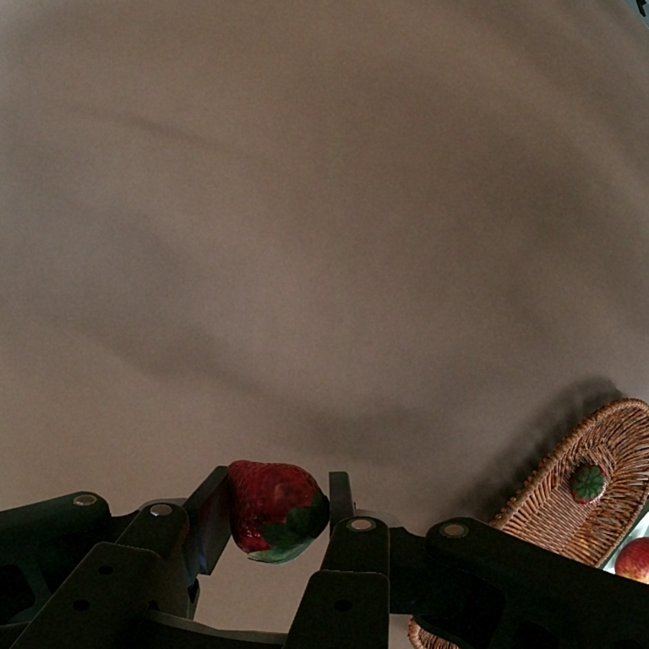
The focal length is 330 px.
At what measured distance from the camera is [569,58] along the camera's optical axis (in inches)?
6.59

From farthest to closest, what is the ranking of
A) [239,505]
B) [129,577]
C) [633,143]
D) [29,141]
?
[633,143] → [29,141] → [239,505] → [129,577]

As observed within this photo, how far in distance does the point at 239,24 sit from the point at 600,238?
30.1cm

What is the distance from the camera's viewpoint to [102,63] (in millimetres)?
135

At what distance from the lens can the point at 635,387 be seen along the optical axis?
0.201 meters

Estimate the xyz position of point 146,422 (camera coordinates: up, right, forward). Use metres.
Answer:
(-0.056, -0.102, 0.161)

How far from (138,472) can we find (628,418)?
1.214ft

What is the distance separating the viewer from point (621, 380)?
197 millimetres

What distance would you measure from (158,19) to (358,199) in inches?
8.01

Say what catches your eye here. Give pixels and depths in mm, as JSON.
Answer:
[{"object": "red strawberry", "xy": [586, 483], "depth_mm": 168}]

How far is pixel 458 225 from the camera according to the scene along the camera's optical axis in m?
0.169

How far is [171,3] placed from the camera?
135 millimetres

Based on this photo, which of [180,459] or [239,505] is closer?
[239,505]

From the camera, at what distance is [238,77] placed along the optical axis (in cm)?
14.9

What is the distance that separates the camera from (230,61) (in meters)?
0.147

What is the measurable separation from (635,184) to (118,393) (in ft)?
1.457

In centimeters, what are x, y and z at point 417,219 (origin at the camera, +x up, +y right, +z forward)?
(5.7, 5.0, 16.7)

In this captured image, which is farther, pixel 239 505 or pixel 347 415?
pixel 347 415
